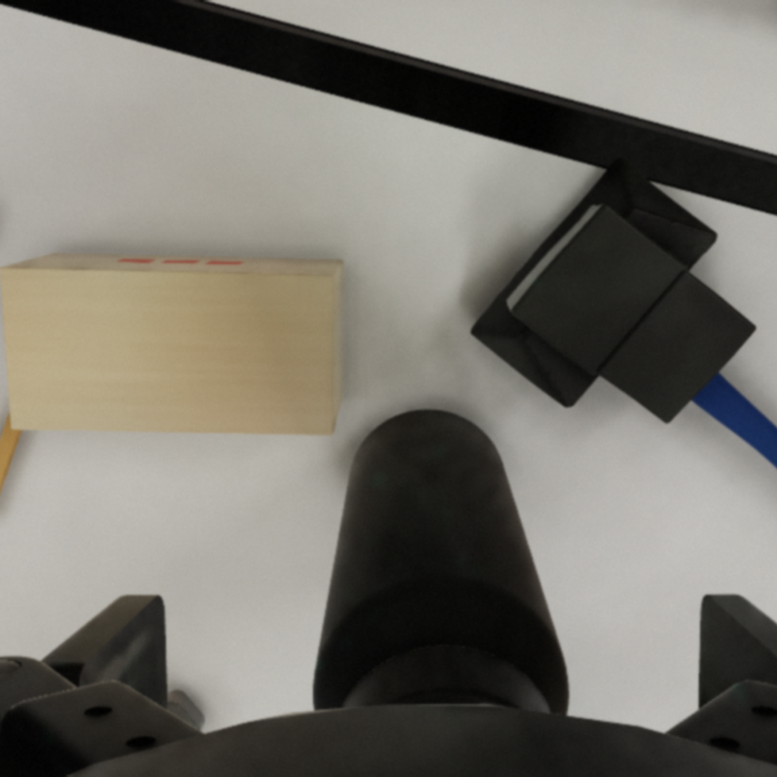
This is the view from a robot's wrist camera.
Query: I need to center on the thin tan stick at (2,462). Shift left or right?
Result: left
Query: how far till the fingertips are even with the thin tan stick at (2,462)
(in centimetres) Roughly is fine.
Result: 29 cm
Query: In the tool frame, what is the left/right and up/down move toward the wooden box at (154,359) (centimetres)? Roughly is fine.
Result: 11 cm left, 4 cm up
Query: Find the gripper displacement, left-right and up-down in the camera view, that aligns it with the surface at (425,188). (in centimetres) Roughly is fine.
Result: 0 cm left, 12 cm up
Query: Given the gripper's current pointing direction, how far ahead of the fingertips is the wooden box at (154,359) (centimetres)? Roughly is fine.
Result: 23 cm
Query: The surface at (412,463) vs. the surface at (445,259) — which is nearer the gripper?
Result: the surface at (412,463)
